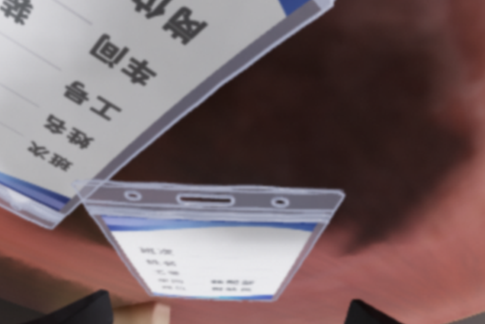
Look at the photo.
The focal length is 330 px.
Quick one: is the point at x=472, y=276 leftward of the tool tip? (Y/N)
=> N
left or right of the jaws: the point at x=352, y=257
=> right
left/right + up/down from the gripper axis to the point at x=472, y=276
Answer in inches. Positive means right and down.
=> 6.2, 1.5
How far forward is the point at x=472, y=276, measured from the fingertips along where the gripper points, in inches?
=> 2.2
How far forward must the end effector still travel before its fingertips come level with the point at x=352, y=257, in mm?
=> 27
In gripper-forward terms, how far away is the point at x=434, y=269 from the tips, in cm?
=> 4.2
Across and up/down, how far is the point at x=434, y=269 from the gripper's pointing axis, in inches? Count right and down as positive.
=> 4.3, 0.6
